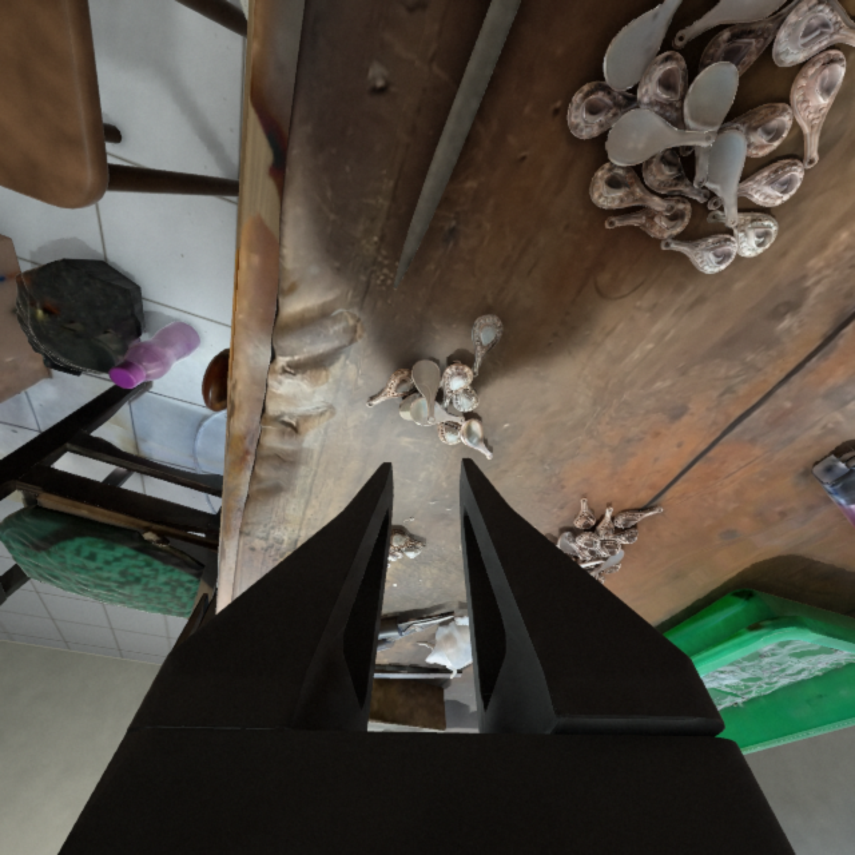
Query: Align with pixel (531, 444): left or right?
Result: Right.
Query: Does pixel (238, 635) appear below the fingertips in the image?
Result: Yes.
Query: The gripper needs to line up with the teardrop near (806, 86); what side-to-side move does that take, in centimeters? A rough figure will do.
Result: Right 9 cm.
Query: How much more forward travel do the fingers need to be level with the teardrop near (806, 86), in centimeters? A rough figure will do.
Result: 3 cm.
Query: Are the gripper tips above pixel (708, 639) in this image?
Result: Yes.
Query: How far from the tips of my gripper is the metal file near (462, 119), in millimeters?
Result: 96 mm.
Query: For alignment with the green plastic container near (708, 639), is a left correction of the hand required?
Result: No.
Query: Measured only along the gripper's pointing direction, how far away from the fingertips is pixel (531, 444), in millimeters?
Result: 31 mm.
